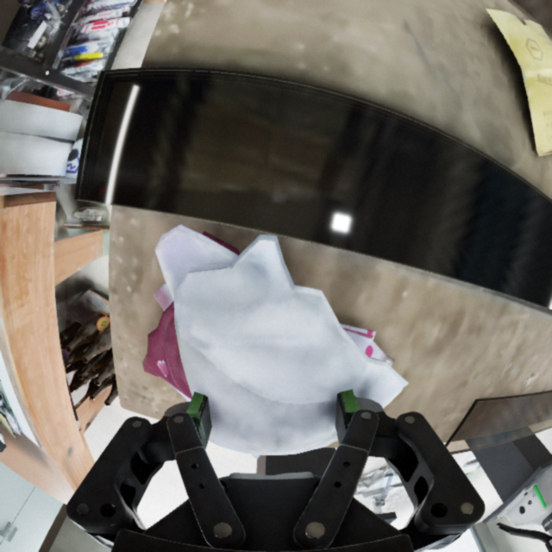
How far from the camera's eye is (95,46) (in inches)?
23.56

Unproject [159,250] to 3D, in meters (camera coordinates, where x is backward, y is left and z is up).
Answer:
(-0.120, 0.054, 0.012)

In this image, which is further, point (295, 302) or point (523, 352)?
point (523, 352)

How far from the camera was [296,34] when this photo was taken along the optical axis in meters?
0.128

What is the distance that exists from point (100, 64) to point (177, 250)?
1096 millimetres

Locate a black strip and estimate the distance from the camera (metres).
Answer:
(143, 157), 0.132 metres

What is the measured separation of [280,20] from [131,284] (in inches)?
8.30

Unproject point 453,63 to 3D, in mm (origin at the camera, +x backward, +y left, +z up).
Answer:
(-127, -131, 157)

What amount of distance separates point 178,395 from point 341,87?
0.258m

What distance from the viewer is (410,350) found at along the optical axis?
191 mm

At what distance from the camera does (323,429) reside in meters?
0.125

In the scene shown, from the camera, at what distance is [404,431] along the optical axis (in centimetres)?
8.9

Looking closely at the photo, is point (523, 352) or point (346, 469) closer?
point (346, 469)

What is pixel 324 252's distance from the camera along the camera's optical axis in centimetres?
16.9

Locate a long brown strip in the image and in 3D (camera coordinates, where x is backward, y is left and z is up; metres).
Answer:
(513, 410), at (-0.216, -0.293, -0.167)

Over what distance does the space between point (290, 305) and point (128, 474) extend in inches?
3.97

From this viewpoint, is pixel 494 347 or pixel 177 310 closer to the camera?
pixel 177 310

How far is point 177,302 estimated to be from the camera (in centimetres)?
11.9

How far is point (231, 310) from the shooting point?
0.117m
